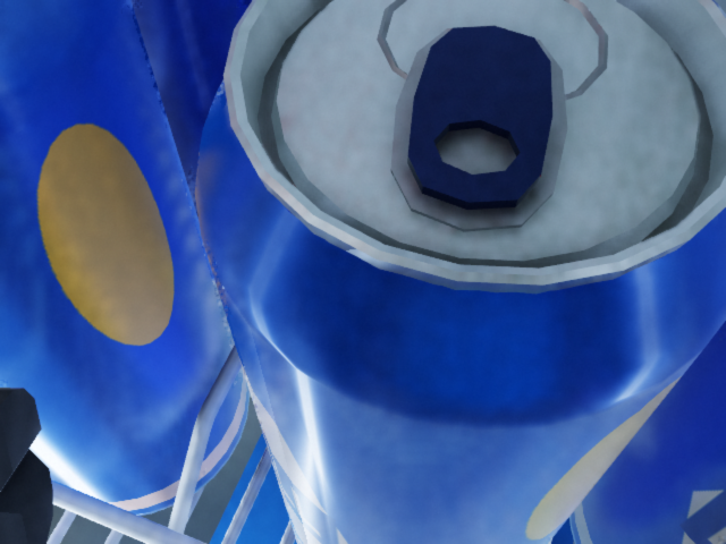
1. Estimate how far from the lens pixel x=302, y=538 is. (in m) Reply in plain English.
Pixel x=302, y=538 lies at roughly 0.165 m from the camera.
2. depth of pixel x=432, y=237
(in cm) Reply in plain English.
Along the camera's viewing axis, pixel x=432, y=237 is 7.1 cm out.
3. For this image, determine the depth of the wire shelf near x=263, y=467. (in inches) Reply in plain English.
The camera sees the wire shelf near x=263, y=467 at a depth of 8.9 in.
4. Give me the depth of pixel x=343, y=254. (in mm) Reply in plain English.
Along the camera's viewing axis, pixel x=343, y=254 is 68 mm out.
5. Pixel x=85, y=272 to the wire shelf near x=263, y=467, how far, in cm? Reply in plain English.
The Euclidean distance from pixel x=85, y=272 to the wire shelf near x=263, y=467 measures 12.0 cm.
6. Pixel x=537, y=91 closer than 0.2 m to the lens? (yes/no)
yes
